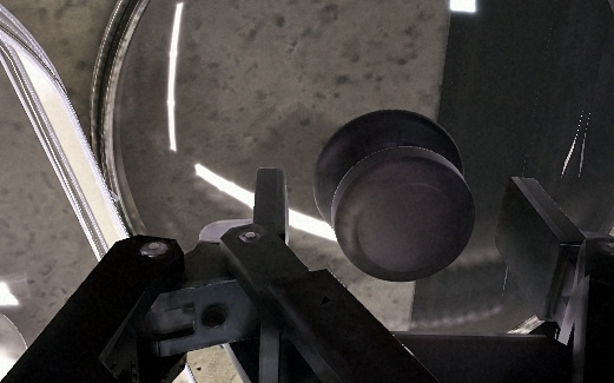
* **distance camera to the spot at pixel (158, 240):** 12.0 centimeters
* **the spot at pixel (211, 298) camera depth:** 11.8 centimeters
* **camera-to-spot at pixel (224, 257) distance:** 12.0 centimeters
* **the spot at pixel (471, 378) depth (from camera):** 9.2 centimeters
